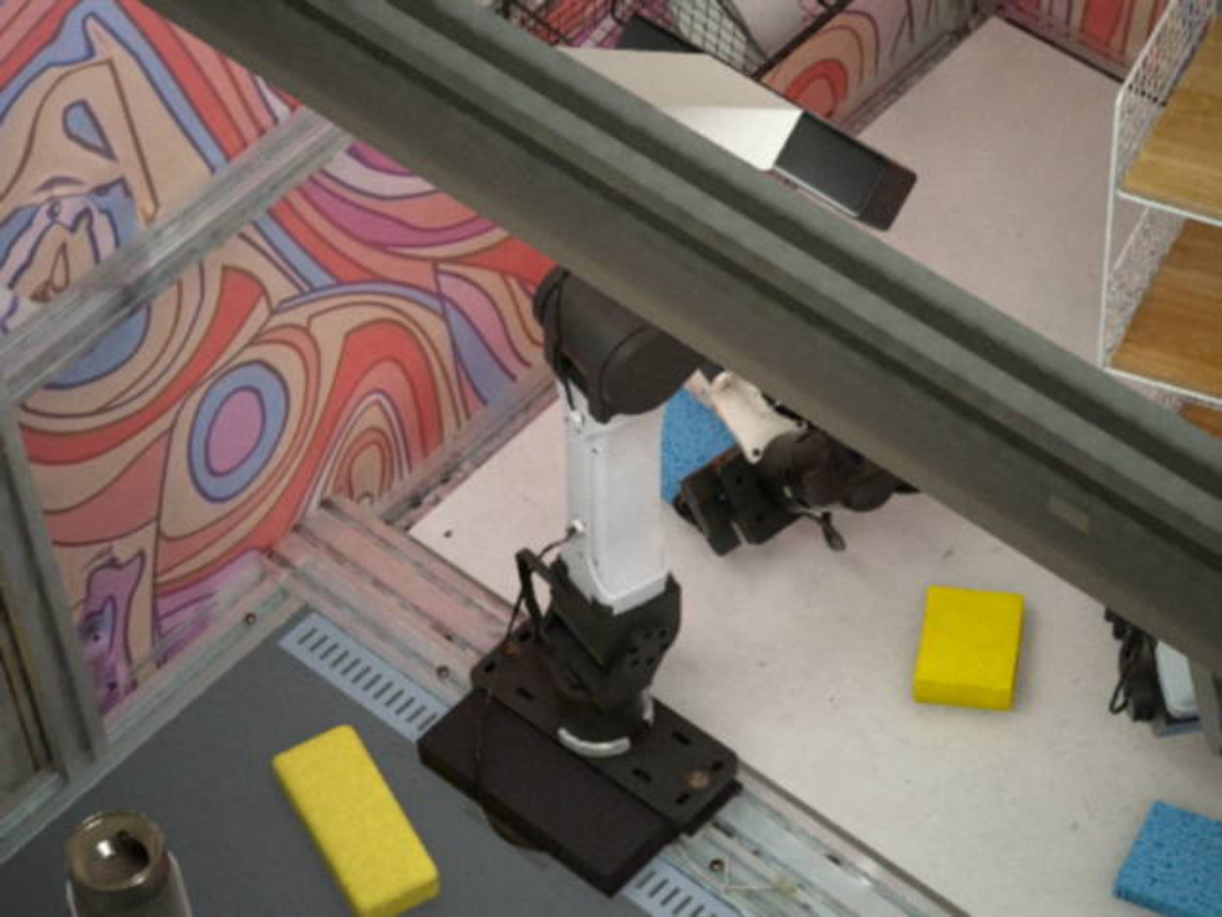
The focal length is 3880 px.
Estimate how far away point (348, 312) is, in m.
2.772
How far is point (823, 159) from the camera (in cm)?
179.3
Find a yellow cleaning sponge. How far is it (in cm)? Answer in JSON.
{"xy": [965, 644], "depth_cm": 270.3}
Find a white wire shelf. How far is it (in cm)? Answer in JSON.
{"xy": [1171, 297], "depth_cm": 261.0}
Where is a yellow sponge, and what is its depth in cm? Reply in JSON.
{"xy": [321, 767], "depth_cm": 267.4}
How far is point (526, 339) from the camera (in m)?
2.982
